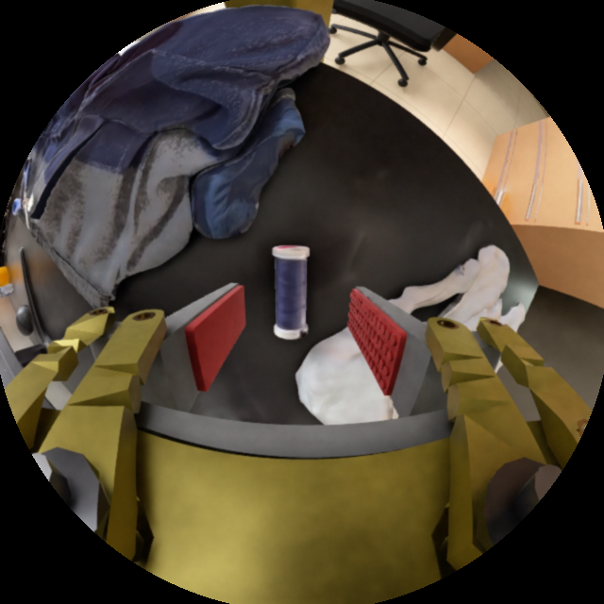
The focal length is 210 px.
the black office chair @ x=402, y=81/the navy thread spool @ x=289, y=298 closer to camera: the navy thread spool
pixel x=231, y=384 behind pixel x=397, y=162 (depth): 1.8 inches
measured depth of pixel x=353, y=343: 5.7 inches
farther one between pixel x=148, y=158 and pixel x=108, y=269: pixel x=108, y=269
